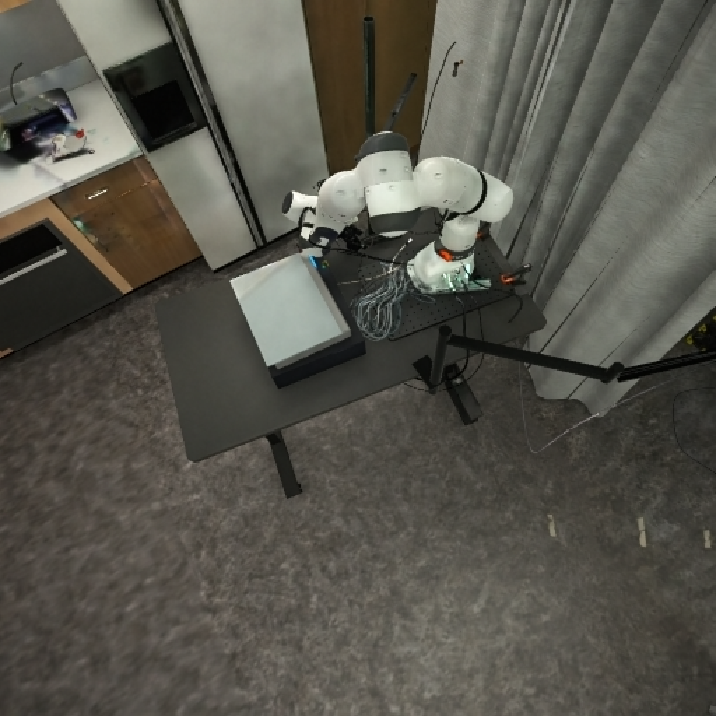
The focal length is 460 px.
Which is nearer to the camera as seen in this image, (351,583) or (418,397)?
(351,583)

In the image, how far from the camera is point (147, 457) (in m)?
2.391

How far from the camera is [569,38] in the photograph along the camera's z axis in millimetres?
1270

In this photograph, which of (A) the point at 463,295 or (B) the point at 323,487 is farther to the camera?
(B) the point at 323,487

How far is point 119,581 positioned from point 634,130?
2.729 m

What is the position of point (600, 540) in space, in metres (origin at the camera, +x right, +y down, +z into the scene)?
(1.097, 0.825, 2.067)

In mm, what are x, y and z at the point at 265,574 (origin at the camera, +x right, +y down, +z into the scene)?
(-430, 1000, 2115)

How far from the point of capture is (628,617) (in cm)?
193.6

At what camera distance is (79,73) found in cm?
226.8

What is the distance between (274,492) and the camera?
89.22 inches

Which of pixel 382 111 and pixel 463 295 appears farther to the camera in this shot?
pixel 382 111

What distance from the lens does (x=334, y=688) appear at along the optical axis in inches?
75.24

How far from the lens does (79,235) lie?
2274 mm

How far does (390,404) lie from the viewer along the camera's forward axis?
2.411 meters

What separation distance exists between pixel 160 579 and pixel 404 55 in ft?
9.608

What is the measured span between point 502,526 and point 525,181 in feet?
4.936

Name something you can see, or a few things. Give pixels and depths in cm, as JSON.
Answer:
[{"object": "kitchen cabinet door", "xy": [140, 245], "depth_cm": 250.6}, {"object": "kitchen drawer", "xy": [113, 186], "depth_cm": 216.9}]

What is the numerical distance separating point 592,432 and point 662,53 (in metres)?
1.630
